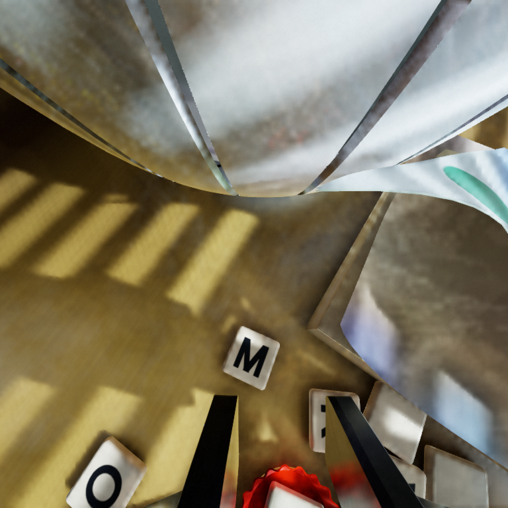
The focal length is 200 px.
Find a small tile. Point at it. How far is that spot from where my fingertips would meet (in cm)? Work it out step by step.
Where the fingertips would meet: at (281, 423), depth ≈ 6.3 cm
Small tile: at (256, 356), depth ≈ 8.2 cm
Ahead = object depth - fingertip depth = 8.2 - 6.3 = 1.9 cm
Right of the fingertips ≈ -0.8 cm
Down from the fingertips ≈ -1.2 cm
Distance = sqrt(ahead^2 + right^2 + down^2) = sqrt(1.9^2 + (-0.8)^2 + (-1.2)^2) = 2.4 cm
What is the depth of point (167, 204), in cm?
11.4
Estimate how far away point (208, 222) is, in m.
0.109
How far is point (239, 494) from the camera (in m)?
0.070
